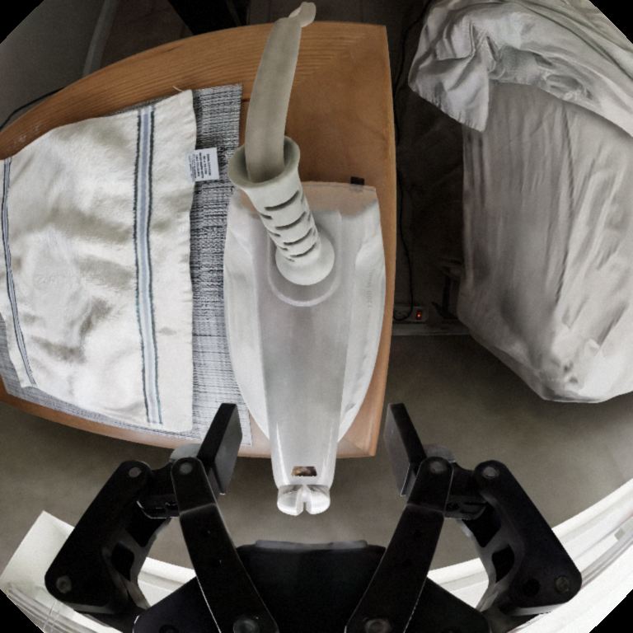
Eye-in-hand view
The distance from the camera to the white cloth towel located at [86, 344] exceeds that to the iron cord located at [268, 111] by 0.175 m.
Comparing the white clothes iron located at [327, 245] with the point at [561, 151], the object at greater depth is the point at [561, 151].
In the comparison between the point at [419, 194] and the point at [78, 413], the closer to the camera is the point at [78, 413].
From the viewpoint of this photo, the point at [174, 344] is 0.231 m away.
The point at [420, 262] has a depth from the camera of 0.833 m.
From the look of it, the point at [572, 243] is 0.238 m from the camera.
